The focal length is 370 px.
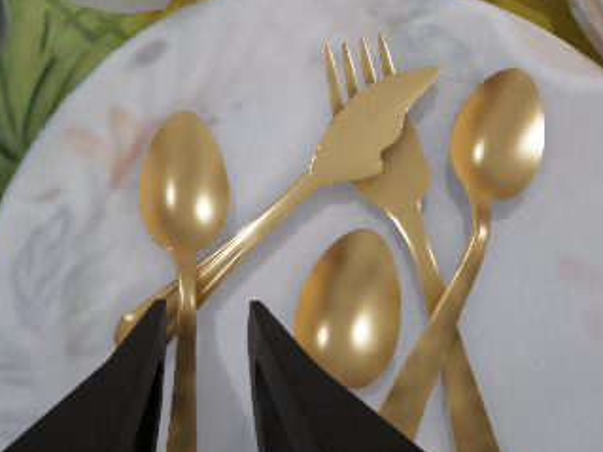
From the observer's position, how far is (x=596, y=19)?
186 millimetres

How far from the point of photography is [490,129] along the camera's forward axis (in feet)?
0.560

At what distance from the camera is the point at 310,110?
0.159m

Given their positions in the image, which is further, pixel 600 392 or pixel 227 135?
pixel 600 392

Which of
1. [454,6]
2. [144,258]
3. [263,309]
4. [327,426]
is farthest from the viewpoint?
[454,6]

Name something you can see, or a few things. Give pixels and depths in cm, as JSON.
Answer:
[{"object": "gold spoon", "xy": [482, 129], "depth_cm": 17.0}]

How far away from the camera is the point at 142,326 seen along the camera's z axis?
0.266 ft

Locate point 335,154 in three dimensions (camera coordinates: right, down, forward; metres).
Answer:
(0.010, -0.028, 0.146)

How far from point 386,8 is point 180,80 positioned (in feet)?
0.294

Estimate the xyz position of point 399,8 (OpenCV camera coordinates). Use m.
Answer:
(0.037, -0.090, 0.159)

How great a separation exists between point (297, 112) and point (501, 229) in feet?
0.296

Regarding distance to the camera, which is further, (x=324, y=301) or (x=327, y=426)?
(x=324, y=301)

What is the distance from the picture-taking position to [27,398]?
0.355 ft

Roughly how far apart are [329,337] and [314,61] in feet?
0.355

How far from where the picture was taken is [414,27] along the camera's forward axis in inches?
6.38

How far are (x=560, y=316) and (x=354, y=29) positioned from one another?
132 mm

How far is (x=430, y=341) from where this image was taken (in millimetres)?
144

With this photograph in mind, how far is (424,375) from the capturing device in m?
0.144
